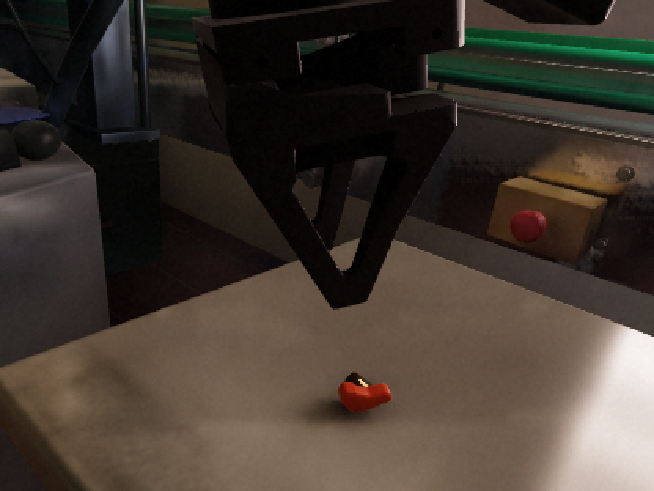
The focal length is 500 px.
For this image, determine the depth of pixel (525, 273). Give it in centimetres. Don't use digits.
One hundred forty-nine centimetres
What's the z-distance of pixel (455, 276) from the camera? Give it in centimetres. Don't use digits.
Thirty-six centimetres
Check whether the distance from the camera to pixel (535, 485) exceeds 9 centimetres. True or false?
True
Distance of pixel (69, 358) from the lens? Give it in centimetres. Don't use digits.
Twenty-three centimetres
